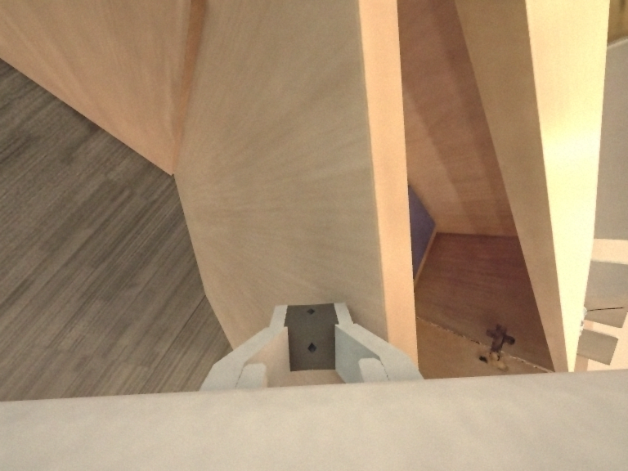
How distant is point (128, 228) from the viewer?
2.246 feet

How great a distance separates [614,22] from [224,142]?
1.386m

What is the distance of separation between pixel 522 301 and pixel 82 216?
1.320m

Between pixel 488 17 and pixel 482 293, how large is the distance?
2.674ft

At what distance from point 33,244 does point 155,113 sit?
63.1 cm

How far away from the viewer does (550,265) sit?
168 millimetres

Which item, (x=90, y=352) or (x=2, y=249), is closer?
(x=2, y=249)

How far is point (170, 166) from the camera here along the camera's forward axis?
1.896ft

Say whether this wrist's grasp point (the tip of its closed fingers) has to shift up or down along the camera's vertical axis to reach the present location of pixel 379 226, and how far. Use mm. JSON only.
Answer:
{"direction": "up", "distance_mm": 39}

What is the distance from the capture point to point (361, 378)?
1.96 inches

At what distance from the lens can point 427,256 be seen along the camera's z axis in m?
0.874

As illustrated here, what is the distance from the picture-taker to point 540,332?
1.793 ft

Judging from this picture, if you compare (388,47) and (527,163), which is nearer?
(388,47)

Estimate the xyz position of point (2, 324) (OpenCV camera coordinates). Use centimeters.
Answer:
(-82.8, 23.6, 55.4)

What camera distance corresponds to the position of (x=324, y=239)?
0.090 meters

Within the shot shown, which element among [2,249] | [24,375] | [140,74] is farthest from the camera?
[24,375]

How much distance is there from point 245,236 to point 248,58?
12.3 cm

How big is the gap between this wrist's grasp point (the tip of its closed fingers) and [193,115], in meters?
0.272

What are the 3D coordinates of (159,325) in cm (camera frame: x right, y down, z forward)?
(-56.0, 32.3, 75.2)

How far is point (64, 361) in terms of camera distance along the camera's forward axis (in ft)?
2.044

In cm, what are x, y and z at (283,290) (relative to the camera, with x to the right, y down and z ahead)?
(-2.1, 3.8, 14.1)

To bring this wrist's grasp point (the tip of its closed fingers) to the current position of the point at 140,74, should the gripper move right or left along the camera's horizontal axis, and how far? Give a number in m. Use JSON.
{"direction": "left", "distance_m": 0.197}

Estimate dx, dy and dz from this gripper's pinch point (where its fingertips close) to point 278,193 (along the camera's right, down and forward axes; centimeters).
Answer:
(-1.8, -5.9, 2.4)

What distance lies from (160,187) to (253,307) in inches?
28.82

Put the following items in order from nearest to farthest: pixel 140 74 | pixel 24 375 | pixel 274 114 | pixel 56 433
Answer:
pixel 56 433
pixel 274 114
pixel 140 74
pixel 24 375

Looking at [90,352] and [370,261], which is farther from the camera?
[90,352]

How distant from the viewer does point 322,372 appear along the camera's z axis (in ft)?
0.398
